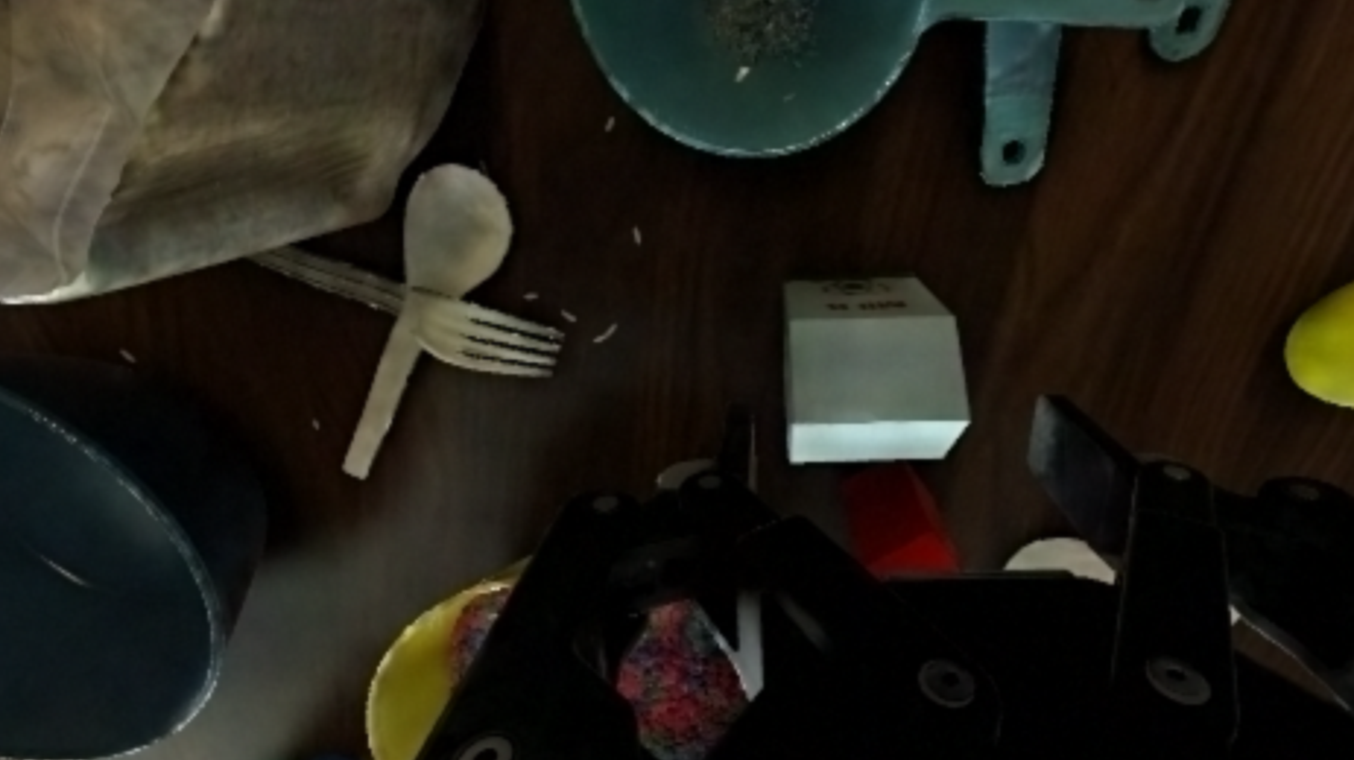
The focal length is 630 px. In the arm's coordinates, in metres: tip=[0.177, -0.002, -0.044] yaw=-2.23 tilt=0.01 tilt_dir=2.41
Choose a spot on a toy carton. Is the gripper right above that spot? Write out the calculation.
Toy carton: pixel (908, 363)
Spot straight below the gripper: (878, 397)
Offset right in the picture ≈ 0.009 m
Offset up in the picture ≈ 0.008 m
Picture right, in the arm's axes = (cos(yaw), sin(yaw)) = (cos(-2.23), sin(-2.23)) = (-0.612, -0.790)
Picture up, in the arm's axes = (-sin(yaw), cos(yaw)) = (0.790, -0.612)
Move = offset right × picture right + offset up × picture up = 0.009 × (-0.612, -0.790) + 0.008 × (0.790, -0.612) = (0.001, -0.012) m
New position = tip + move = (0.177, -0.002) + (0.001, -0.012) = (0.178, -0.014) m
Length of the move = √(0.001² + (-0.012)²) = 0.012 m
Lined up (within 0.02 m)? 0.012 < 0.02, so yes
